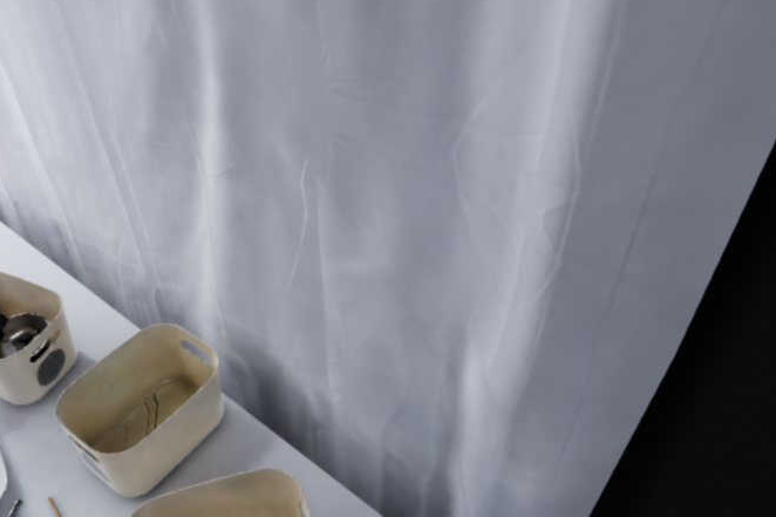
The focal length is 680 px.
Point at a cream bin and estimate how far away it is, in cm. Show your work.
Location: (131, 439)
Edges: (104, 357), (190, 451)
Span in pixels = sqrt((190 - 104)^2 + (451 - 357)^2) = 127 px
Physical span: about 21.4 cm
Depth = focal length * physical span / span in pixels = 680 * 21.4 / 127 = 114.6 cm
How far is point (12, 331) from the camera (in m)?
1.289
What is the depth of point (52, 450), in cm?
116.6
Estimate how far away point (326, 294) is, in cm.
97.8
